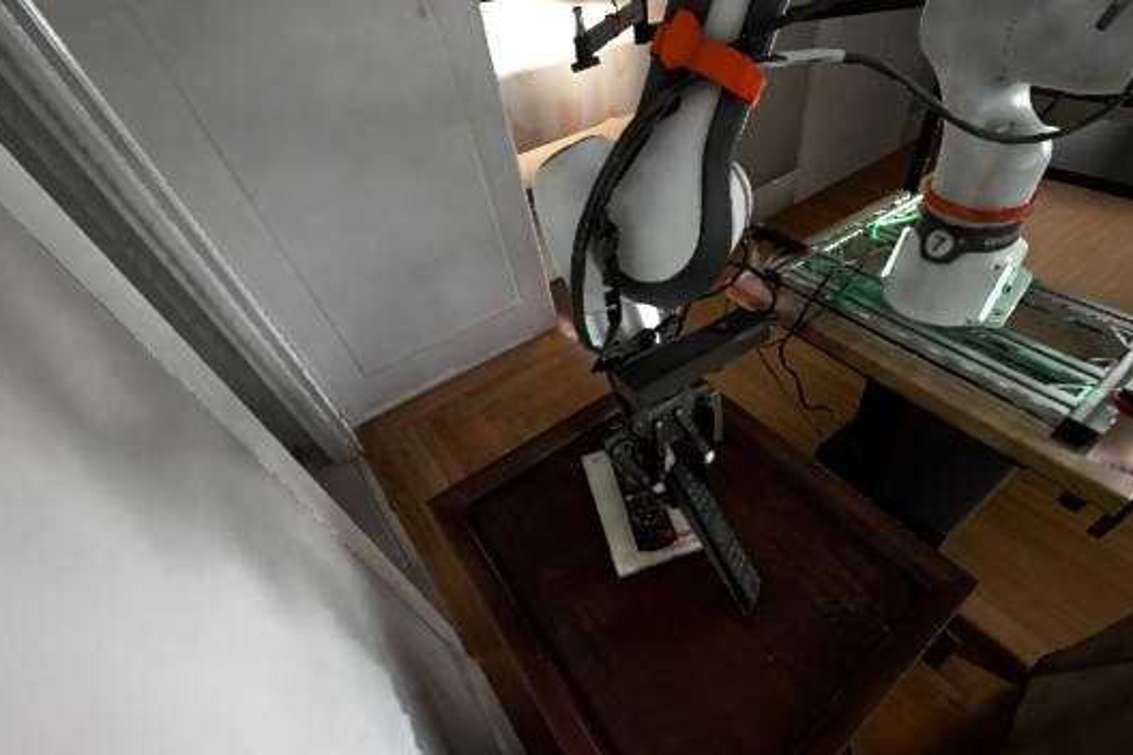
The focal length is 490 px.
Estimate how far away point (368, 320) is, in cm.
154.6
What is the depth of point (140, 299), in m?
0.507
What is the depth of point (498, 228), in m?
1.652
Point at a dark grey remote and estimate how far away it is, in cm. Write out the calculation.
Location: (692, 496)
Edges: (672, 463), (755, 604)
Size in pixels = sqrt((755 - 672)^2 + (604 - 463)^2) = 164 px
Real size ≈ 17.4 cm
Distance = focal length * real size / size in pixels = 490 * 17.4 / 164 = 52.0 cm
